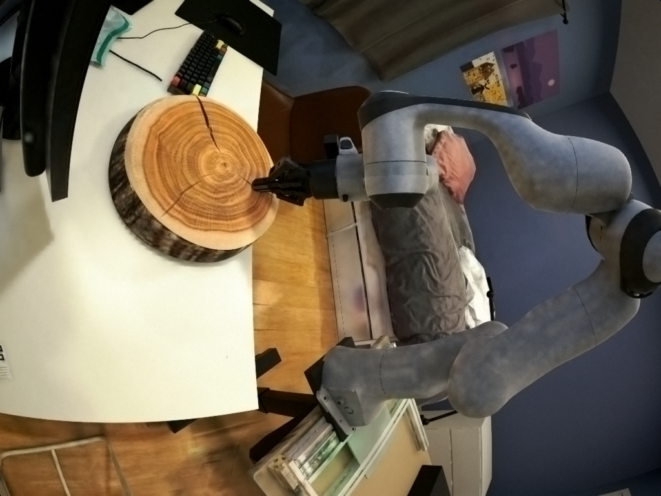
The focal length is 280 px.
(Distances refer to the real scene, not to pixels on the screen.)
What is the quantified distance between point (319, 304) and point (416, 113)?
5.210 feet

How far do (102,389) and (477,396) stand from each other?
535mm

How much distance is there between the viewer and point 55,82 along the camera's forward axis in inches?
3.99

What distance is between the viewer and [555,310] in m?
0.328

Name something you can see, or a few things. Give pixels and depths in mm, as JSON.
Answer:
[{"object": "black keyboard", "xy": [201, 77], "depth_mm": 551}, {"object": "black mouse", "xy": [237, 29], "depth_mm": 706}, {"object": "log slice", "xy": [180, 202], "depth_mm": 408}]

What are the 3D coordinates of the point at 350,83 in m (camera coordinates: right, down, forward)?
(0.132, -1.067, 1.633)

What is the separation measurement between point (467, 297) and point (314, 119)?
1.375m

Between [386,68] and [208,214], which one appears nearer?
[208,214]

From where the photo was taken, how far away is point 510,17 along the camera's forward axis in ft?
3.251

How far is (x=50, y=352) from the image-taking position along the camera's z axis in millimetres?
236

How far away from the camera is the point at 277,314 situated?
153.5 centimetres

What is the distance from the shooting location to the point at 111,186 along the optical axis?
361 millimetres

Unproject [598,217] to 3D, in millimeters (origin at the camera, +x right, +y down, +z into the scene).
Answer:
(371, -41, 267)

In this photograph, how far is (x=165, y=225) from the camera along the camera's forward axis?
0.381m

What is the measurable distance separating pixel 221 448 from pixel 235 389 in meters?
0.915

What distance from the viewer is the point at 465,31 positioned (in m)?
1.144

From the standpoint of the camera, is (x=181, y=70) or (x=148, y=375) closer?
(x=148, y=375)

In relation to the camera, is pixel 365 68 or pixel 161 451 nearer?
pixel 161 451
